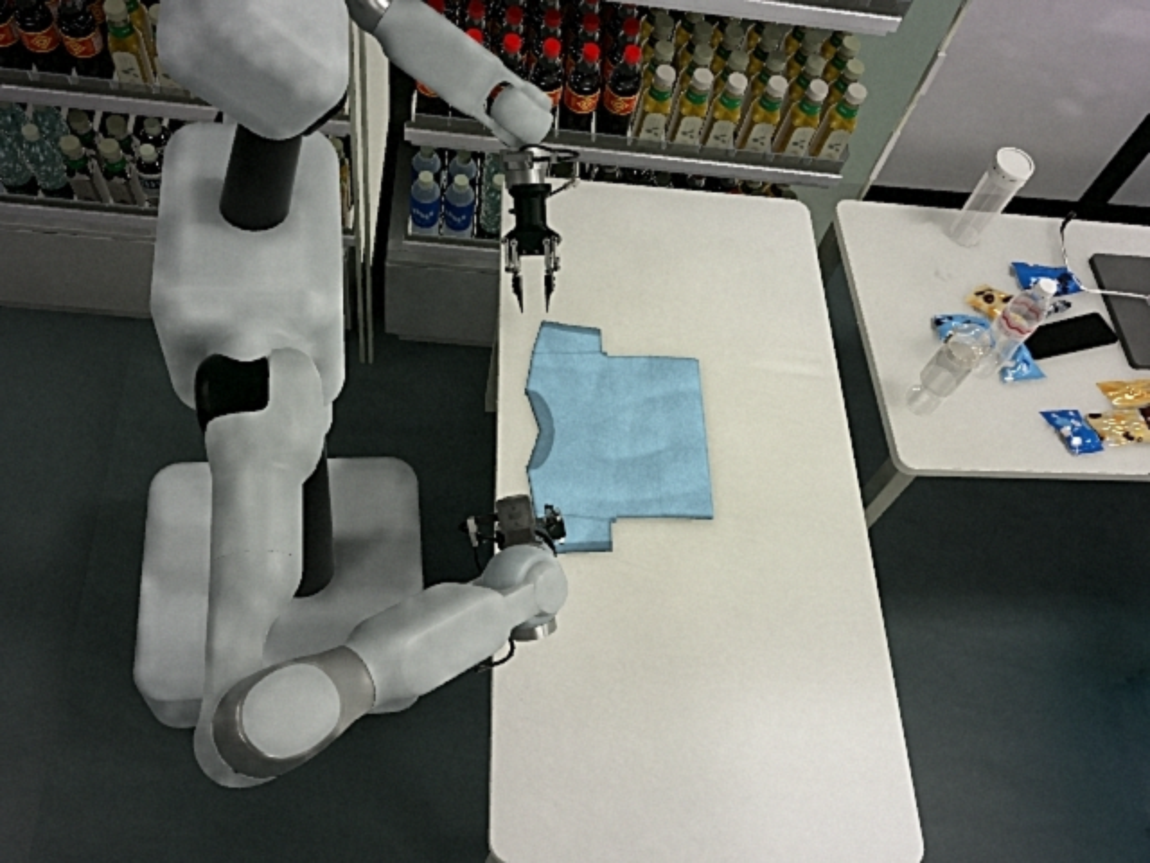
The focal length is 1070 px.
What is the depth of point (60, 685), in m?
2.11
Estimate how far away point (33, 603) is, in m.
2.18
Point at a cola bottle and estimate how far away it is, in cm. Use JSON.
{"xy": [584, 71], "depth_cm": 195.8}
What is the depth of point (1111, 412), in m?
1.87
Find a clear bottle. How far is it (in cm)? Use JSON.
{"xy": [922, 400], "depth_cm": 177.4}
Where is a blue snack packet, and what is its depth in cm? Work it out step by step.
Position in the image: (1091, 443)
Edges: (1057, 410), (1094, 451)
Apparent span = sqrt((1094 - 1057)^2 + (451 - 410)^2) = 55 px
Physical span ≈ 9.2 cm
Depth = focal length * physical span / apparent span = 1070 * 9.2 / 55 = 179.0 cm
